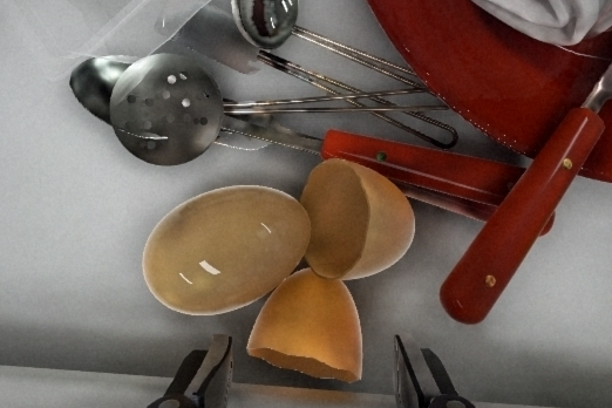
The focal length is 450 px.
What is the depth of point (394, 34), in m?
0.169
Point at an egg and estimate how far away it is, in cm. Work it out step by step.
Position in the image: (242, 236)
Edges: (148, 287), (304, 209)
Span in pixels = √((304 - 148)² + (287 - 209)²) = 174 px
Actual span ≈ 5.9 cm
Depth = focal length × actual span / span in pixels = 450 × 5.9 / 174 = 15.3 cm
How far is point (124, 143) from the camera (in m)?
0.183
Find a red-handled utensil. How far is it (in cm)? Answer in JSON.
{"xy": [496, 184], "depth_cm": 16.8}
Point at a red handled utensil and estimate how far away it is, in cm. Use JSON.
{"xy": [459, 292], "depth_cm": 14.3}
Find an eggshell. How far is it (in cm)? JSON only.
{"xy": [344, 237], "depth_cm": 18.7}
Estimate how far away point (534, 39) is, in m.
0.186
